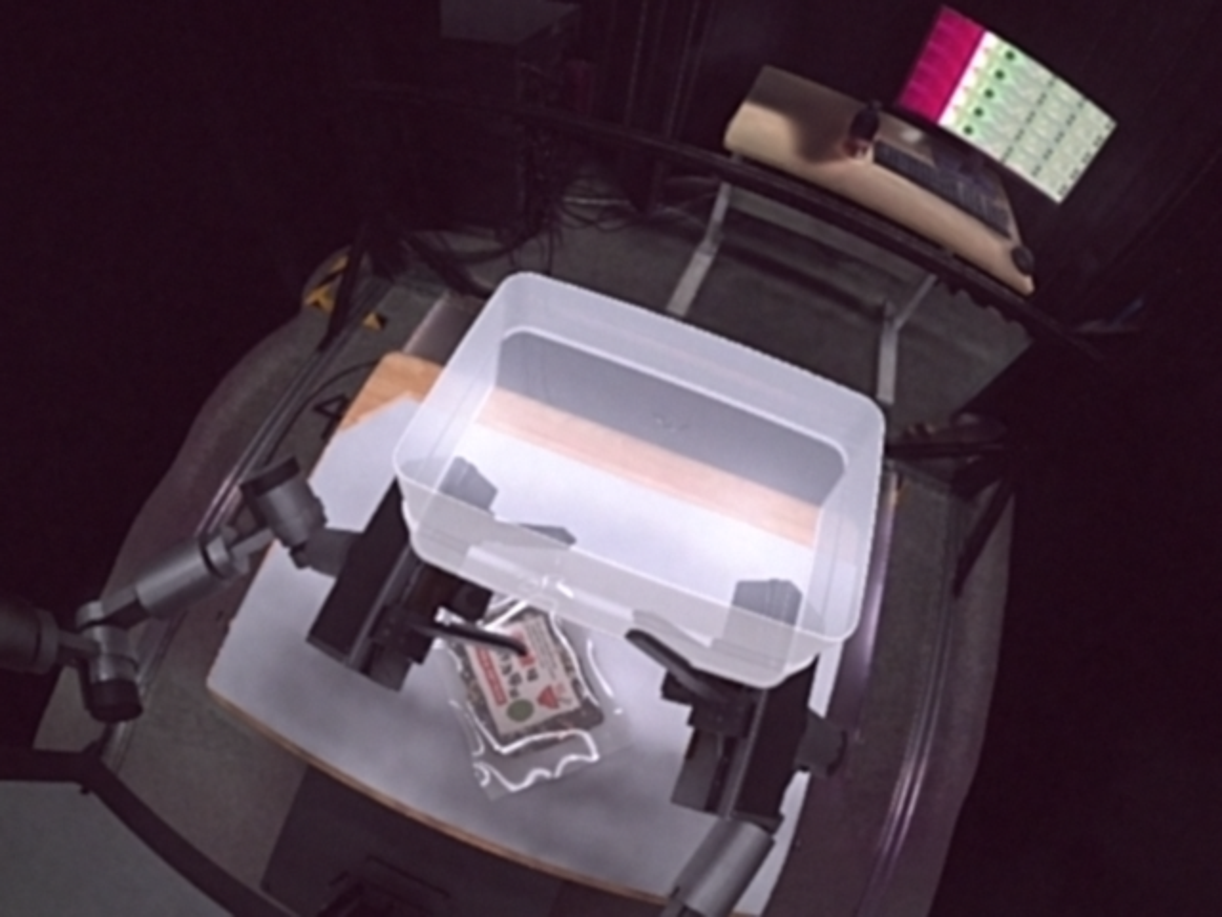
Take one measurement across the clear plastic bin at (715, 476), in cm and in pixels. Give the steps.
True span: about 16.1 cm
Edge pixels: (590, 630), (702, 332)
Span in the image = sqrt((702 - 590)^2 + (630 - 332)^2) = 318 px
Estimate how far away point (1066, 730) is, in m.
0.94
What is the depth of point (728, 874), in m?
0.35
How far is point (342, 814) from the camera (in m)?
0.75
